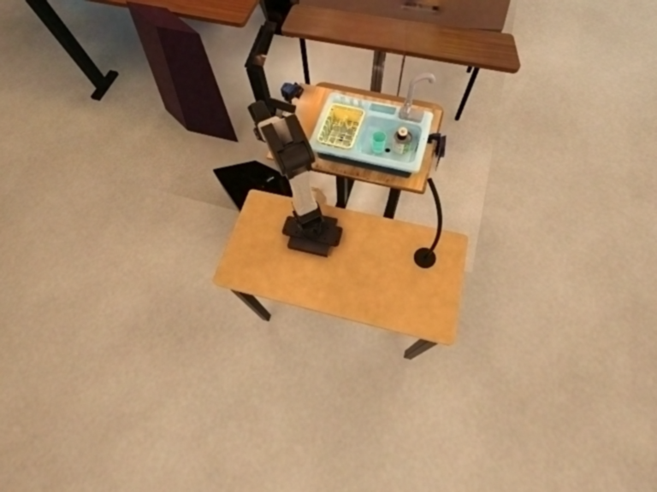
Input: Give the depth of the yellow dish rack @ (342, 109) relative to the camera.
Output: 1.32 metres
Input: Give me the range from the camera to the dark blue clamp @ (287, 90).
Output: 1.38 metres
Input: How distant is the spot at pixel (372, 299) from the yellow dish rack @ (342, 109)?
Output: 0.71 metres
Input: distance from the light blue toy sink @ (393, 118) to the spot at pixel (256, 224)?
Output: 0.62 metres
